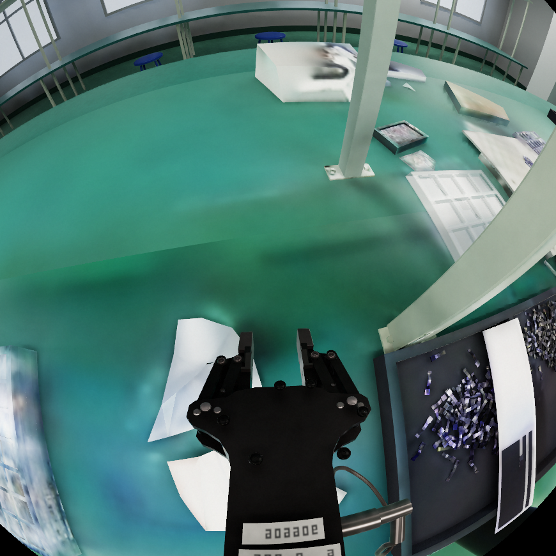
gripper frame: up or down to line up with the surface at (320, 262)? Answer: In the gripper's frame, pointing straight at the surface at (320, 262) requires the gripper to move down.
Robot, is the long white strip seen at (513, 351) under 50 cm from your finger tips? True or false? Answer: true
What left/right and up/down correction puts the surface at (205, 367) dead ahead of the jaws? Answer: Adjust 7.8 cm left and 12.0 cm down.
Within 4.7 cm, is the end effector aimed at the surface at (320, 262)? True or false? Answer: false
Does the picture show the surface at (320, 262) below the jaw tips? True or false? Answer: False.
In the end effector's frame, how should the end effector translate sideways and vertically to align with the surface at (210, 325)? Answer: The gripper should go 7.5 cm left and 8.6 cm down.
